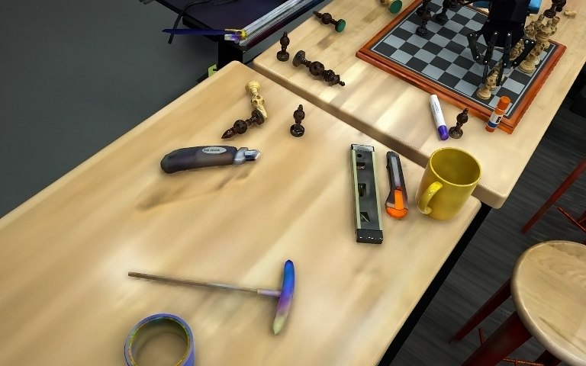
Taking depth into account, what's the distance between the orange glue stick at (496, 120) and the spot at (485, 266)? about 1.15 m
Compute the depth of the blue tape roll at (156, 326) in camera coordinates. about 0.71 m
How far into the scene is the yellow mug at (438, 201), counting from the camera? about 0.87 m
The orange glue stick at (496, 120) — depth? about 1.04 m
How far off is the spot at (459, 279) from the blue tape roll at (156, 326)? about 1.53 m
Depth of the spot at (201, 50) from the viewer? about 2.67 m
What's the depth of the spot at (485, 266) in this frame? about 2.04 m
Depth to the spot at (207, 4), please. about 1.42 m
